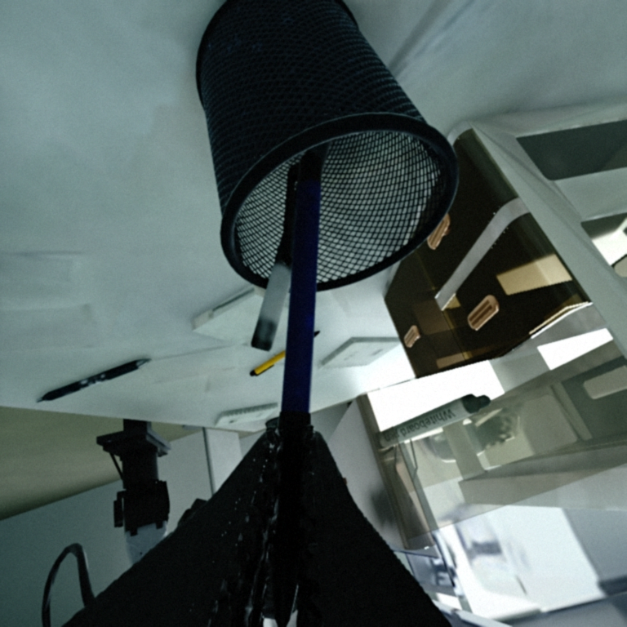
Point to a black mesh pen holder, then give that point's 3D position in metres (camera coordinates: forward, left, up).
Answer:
(252, 84), at (0.116, 0.019, 0.073)

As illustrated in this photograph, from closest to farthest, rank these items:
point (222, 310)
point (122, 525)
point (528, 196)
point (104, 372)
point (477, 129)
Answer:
point (528, 196) < point (477, 129) < point (222, 310) < point (104, 372) < point (122, 525)

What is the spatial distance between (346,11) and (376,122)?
92 millimetres

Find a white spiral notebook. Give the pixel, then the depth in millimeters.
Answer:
[263,414], 744 millimeters

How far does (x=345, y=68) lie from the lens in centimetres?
11.2

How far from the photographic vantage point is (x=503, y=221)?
0.202 m

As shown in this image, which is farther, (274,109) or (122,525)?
(122,525)

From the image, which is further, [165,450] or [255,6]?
[165,450]

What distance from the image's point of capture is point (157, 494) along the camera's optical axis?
649 millimetres

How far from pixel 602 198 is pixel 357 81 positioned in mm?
172

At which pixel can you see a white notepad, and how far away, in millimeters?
(368, 349), 555 millimeters

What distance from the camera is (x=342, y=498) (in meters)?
0.063

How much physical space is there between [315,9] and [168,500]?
740 millimetres

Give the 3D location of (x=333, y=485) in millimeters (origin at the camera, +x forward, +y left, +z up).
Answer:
(67, -4, -32)

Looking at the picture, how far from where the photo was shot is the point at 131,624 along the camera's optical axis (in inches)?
1.49

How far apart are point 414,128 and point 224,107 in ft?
0.215

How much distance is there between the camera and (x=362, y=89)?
0.106 meters

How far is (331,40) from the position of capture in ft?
0.392

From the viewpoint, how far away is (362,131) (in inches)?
3.85

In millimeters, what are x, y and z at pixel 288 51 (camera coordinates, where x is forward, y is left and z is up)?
(117, 8, 84)
